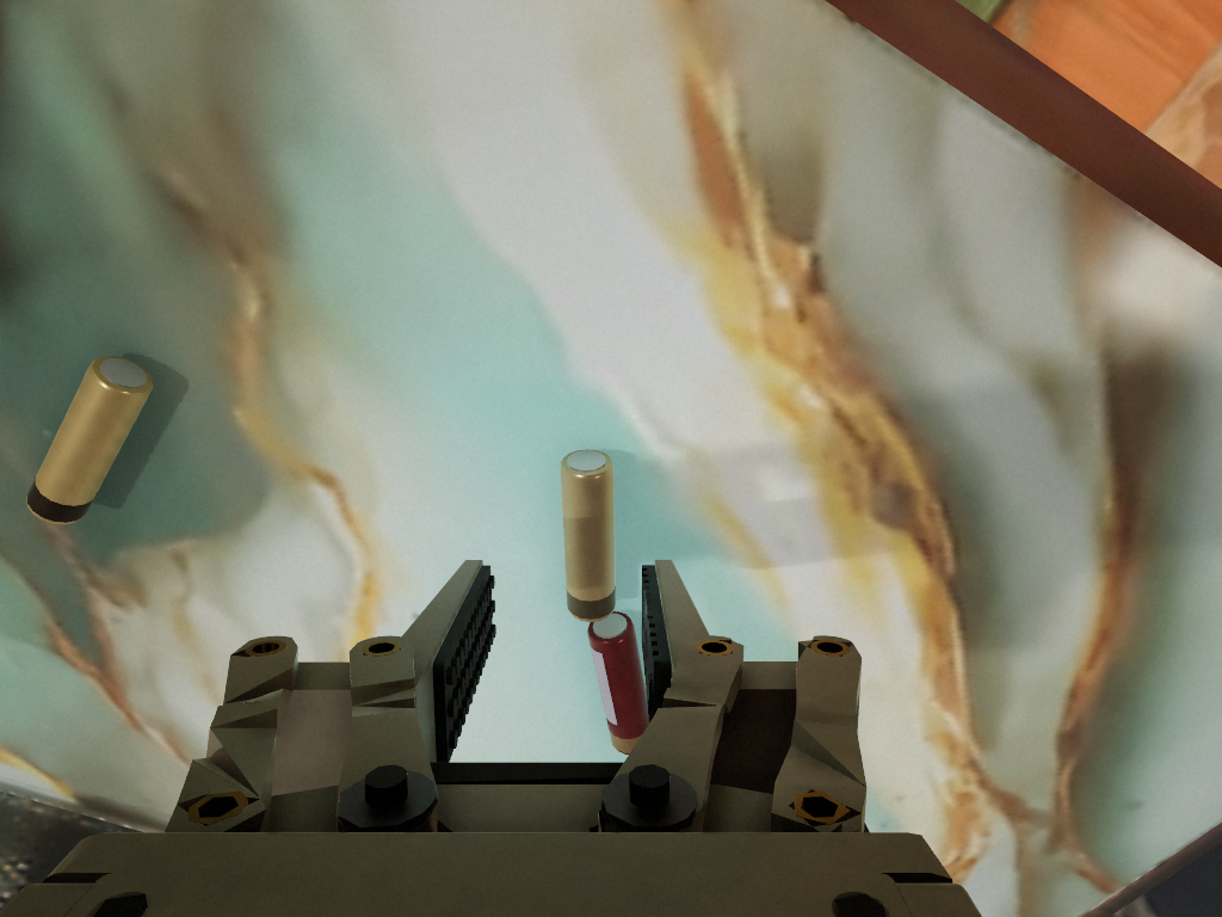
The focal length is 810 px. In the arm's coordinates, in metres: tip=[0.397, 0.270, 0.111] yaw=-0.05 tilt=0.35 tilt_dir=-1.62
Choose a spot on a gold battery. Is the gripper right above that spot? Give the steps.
Gold battery: pixel (593, 479)
Spot straight below the gripper: (572, 542)
Offset right in the picture ≈ 0.005 m
Offset up in the picture ≈ 0.020 m
Picture right, in the arm's axes = (cos(yaw), sin(yaw)) = (cos(-0.05), sin(-0.05)) = (0.999, -0.050)
Picture up, in the arm's axes = (-sin(yaw), cos(yaw)) = (0.050, 0.999)
Move = offset right · picture right + offset up · picture up = 0.005 · (0.999, -0.050) + 0.020 · (0.050, 0.999) = (0.006, 0.020) m
Goal = tip + move = (0.397, 0.270) + (0.006, 0.020) = (0.403, 0.290) m
Distance to move = √(0.006² + 0.020²) = 0.021 m
Lined up (within 0.02 m)? 0.021 ≥ 0.02, so no
